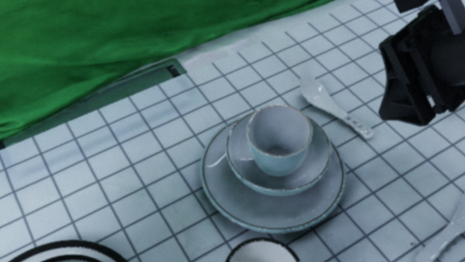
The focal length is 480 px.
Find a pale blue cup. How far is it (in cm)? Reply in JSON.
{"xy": [293, 134], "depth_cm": 58.6}
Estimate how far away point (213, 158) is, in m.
0.613
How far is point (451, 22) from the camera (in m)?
0.459
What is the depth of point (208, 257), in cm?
53.9
